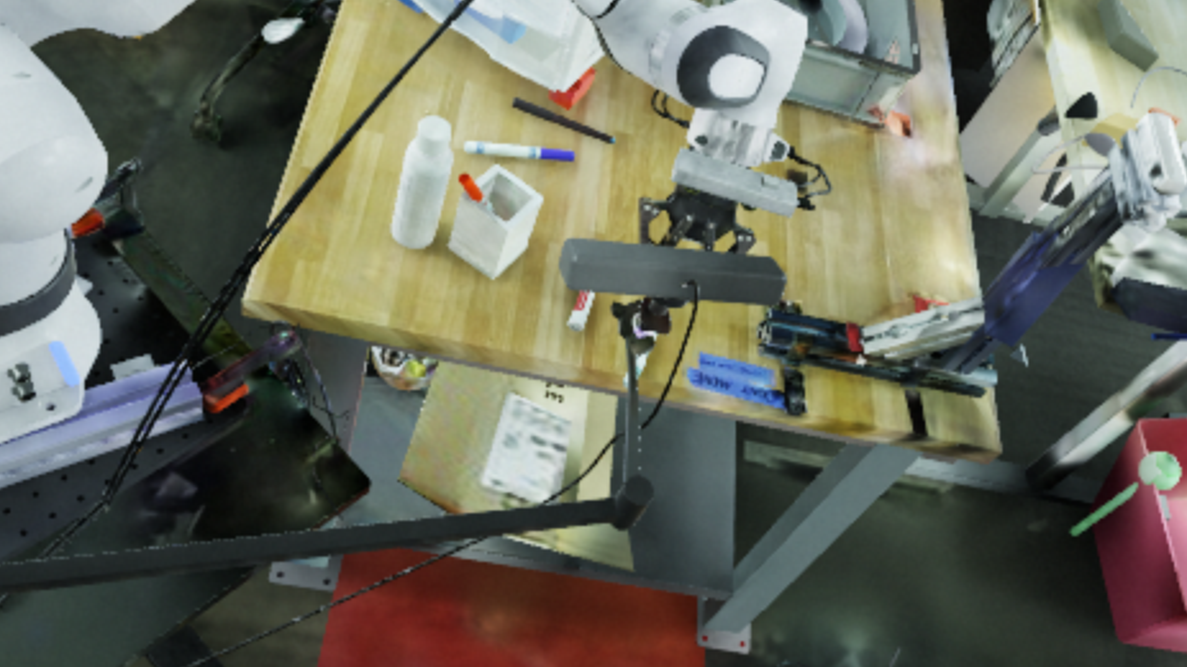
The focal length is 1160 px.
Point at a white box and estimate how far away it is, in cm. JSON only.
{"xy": [480, 242], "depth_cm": 130.2}
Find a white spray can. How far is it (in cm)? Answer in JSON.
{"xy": [416, 183], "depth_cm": 123.6}
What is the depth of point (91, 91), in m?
2.223
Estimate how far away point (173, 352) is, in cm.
113.1
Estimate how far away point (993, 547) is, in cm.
227.2
